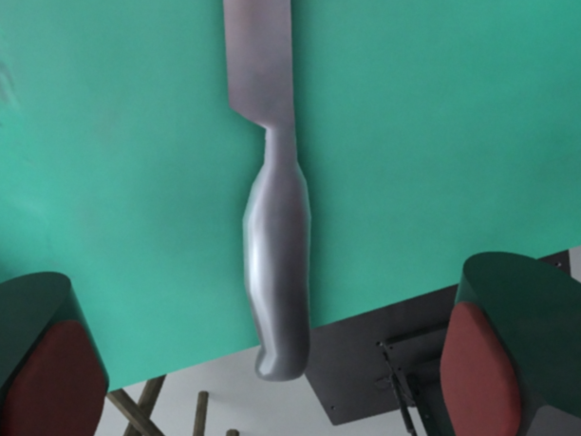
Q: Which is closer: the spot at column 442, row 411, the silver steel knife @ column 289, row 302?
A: The silver steel knife @ column 289, row 302.
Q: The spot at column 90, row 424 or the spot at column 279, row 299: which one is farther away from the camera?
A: The spot at column 279, row 299.
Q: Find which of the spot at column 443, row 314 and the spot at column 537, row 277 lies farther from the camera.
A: The spot at column 443, row 314.
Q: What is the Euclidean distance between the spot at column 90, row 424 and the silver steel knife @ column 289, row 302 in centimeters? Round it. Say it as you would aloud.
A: Seven centimetres.
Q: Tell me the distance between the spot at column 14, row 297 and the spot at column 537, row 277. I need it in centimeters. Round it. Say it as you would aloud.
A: Thirteen centimetres.
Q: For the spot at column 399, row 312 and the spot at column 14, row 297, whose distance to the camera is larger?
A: The spot at column 399, row 312.
